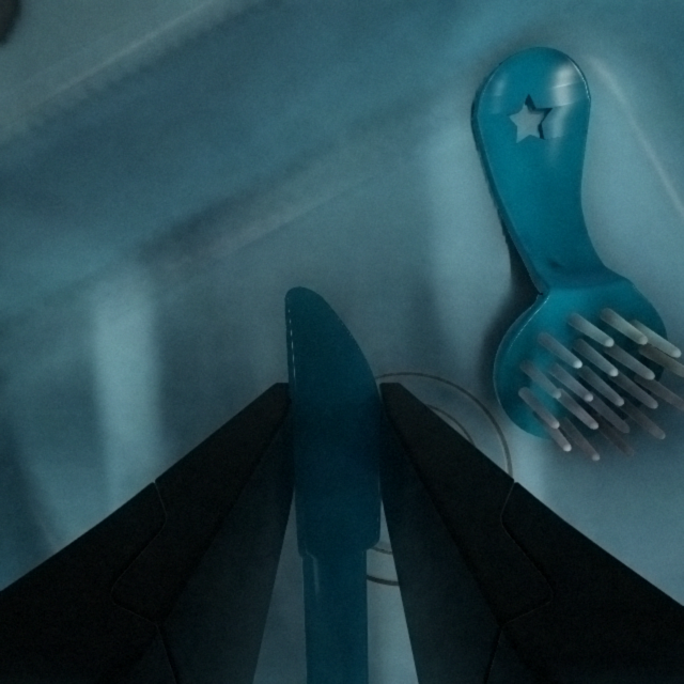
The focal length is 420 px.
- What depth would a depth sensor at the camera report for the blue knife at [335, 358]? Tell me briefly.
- I'd estimate 70 mm.
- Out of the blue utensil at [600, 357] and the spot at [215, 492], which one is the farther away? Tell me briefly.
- The blue utensil at [600, 357].
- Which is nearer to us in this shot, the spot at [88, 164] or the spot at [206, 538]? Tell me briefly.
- The spot at [206, 538], by the look of it.
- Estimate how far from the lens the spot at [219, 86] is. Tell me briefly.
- The camera is 62 mm from the spot at [219, 86].
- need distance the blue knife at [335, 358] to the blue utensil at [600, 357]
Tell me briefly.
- About 55 mm apart.
